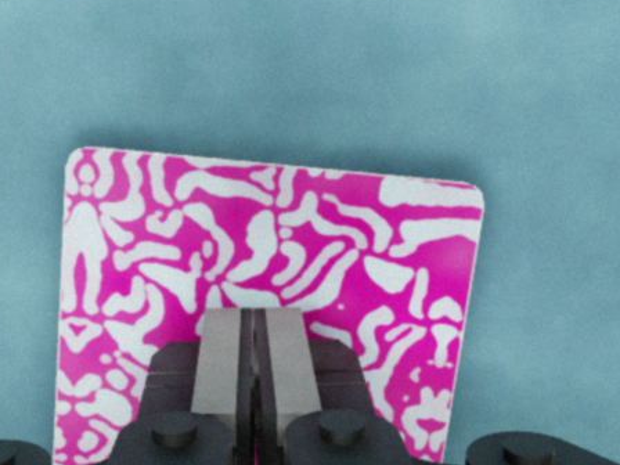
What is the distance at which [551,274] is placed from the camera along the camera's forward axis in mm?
162

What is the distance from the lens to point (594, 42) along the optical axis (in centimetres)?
15.1

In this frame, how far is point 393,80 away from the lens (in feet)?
0.50

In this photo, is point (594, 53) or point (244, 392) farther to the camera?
point (594, 53)

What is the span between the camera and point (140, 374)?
162 millimetres

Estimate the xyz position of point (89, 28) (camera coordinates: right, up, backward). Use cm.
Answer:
(-3.0, 2.8, -14.8)

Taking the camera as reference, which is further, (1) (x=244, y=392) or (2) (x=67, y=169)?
(2) (x=67, y=169)

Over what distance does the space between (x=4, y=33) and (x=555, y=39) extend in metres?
0.07

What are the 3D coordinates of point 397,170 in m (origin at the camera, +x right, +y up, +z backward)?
(0.012, 0.009, -0.156)

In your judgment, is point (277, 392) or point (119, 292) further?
point (119, 292)

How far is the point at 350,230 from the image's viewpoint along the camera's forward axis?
156mm

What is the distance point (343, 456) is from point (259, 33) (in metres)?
0.06

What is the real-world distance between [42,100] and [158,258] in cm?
2.7

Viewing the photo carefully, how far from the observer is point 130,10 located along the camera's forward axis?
0.15 m

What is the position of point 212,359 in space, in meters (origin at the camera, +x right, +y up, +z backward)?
(-0.012, -0.016, -0.138)

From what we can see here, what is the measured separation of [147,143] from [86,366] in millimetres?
34

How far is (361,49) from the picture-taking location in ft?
0.49

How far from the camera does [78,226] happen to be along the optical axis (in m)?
0.15

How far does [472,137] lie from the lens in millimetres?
155

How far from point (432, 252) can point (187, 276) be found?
35 millimetres

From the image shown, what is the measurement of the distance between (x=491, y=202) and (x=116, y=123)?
54 millimetres
